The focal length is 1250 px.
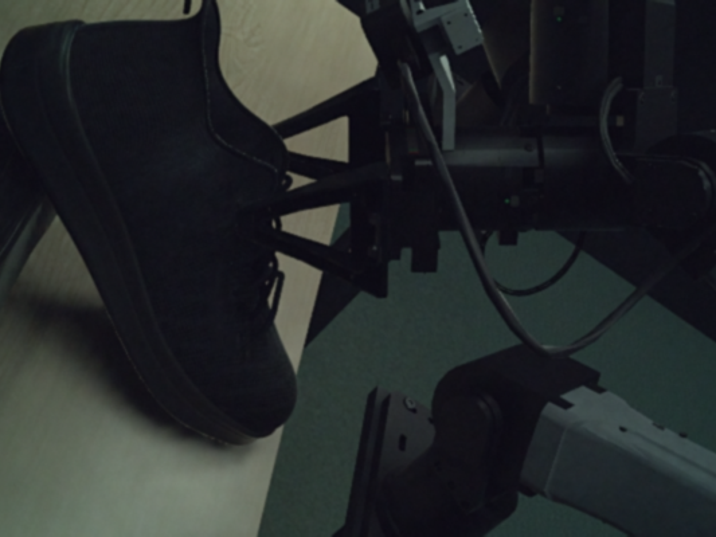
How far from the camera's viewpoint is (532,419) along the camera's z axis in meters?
0.680

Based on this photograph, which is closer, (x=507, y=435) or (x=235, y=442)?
(x=507, y=435)

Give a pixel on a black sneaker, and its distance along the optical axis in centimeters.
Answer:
[179, 275], 66.9 centimeters

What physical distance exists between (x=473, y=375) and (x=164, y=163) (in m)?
0.208

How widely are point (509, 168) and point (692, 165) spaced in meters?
0.097

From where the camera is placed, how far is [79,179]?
0.643 m

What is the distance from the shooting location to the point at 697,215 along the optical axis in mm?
592

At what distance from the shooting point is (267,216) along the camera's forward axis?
0.627 meters

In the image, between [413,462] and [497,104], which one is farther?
[497,104]

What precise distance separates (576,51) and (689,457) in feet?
0.719

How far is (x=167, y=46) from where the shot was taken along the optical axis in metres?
0.632

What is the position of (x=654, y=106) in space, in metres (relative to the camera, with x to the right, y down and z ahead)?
(0.153, -0.083, 0.643)

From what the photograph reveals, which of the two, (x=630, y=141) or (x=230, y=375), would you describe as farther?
(x=230, y=375)

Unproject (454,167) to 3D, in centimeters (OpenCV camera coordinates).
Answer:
(5.0, -5.3, 64.9)

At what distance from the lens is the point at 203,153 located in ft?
2.136

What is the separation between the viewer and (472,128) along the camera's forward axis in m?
0.666

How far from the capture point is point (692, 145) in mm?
603

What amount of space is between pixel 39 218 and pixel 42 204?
22mm
